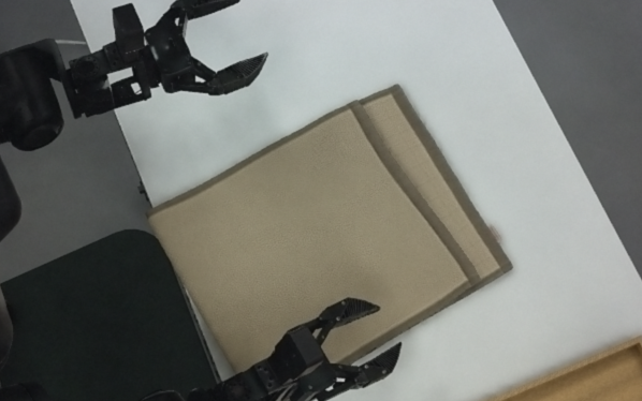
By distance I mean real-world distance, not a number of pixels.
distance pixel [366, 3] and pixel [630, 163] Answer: Measured in 3D, the distance from pixel [366, 3] to pixel [630, 163] is 3.3 ft.
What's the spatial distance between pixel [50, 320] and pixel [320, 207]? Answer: Pixel [50, 320] and pixel [320, 207] are 2.3 ft apart.
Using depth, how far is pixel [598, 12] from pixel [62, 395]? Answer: Going straight from pixel [598, 12] to pixel [62, 395] covers 4.8 ft.
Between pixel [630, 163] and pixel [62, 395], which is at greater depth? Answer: Of pixel [630, 163] and pixel [62, 395], the camera is farther from pixel [630, 163].
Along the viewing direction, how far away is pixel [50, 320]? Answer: Pixel [50, 320] sits 7.0 ft from the camera.
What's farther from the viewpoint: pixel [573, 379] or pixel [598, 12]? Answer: Of the pair pixel [573, 379] and pixel [598, 12], the one farther out is pixel [598, 12].
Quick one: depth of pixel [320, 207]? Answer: The range from the camera to pixel [320, 207] is 5.6 ft.
